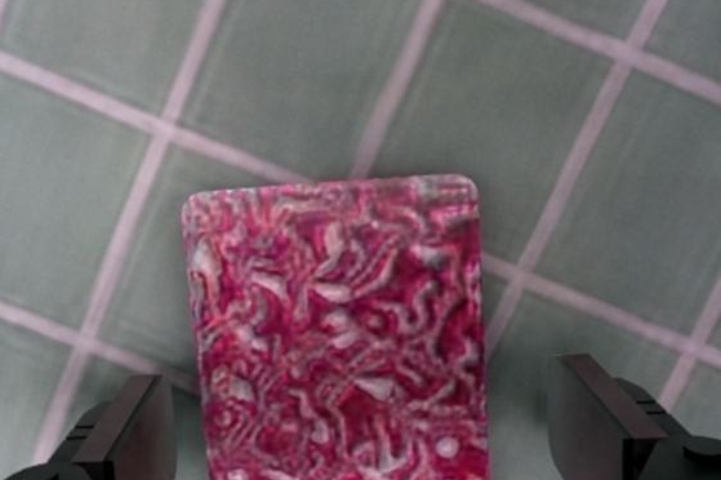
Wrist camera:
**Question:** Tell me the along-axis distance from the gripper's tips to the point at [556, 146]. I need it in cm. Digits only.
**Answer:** 0.6

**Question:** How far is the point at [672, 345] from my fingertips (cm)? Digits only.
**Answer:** 6.5

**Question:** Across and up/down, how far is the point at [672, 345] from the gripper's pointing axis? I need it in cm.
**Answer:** right: 6.3; up: 1.2

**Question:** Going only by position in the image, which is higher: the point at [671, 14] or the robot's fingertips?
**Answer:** the point at [671, 14]

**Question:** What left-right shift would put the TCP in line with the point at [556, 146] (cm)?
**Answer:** right: 3.8

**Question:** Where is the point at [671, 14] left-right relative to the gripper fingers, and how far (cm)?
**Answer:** right: 5.8

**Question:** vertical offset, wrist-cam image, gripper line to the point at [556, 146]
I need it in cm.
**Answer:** up: 5.1

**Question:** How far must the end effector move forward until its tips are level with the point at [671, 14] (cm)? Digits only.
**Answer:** 0.6

